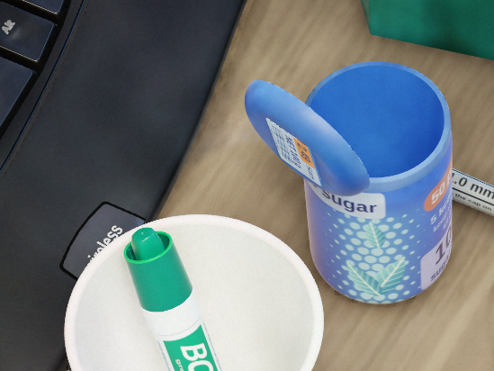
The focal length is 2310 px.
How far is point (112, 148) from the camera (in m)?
0.935
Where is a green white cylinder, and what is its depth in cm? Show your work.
Position in the image: (178, 338)
Edge pixels: (158, 346), (206, 329)
Size in the image = √((206 - 158)² + (346 - 329)²) = 51 px
Actual size ≈ 1.8 cm
Distance = focal length × actual size / size in the image = 2310 × 1.8 / 51 = 81.5 cm
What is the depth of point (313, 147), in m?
0.791
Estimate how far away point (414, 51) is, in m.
0.981
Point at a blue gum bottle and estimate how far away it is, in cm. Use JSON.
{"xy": [390, 155], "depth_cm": 91.2}
